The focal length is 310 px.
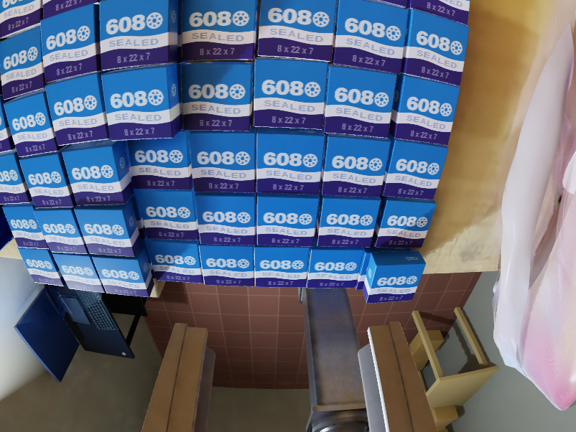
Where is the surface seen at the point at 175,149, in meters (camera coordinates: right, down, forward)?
(-0.060, -0.036, 0.155)

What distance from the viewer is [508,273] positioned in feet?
0.584

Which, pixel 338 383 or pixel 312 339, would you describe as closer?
pixel 338 383

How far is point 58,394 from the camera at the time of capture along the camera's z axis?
1.133 meters

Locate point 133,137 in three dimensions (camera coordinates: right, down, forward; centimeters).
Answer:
(-7.6, -4.0, 13.6)

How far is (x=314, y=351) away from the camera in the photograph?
2.233 feet

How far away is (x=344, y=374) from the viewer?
24.43 inches

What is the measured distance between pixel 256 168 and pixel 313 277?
87mm

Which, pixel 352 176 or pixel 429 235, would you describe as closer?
pixel 352 176

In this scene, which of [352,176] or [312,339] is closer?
[352,176]

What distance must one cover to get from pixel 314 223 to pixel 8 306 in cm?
148.8

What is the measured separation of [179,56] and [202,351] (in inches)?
5.20

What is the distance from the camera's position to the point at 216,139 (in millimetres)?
154

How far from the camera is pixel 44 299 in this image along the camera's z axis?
3.526 ft

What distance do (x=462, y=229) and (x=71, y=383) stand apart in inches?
78.60

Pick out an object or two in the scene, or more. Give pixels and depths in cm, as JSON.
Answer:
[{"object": "stacked blue box", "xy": [57, 224], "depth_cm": 15.8}]

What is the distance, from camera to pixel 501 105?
0.158 metres

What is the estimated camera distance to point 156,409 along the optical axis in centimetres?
7.5
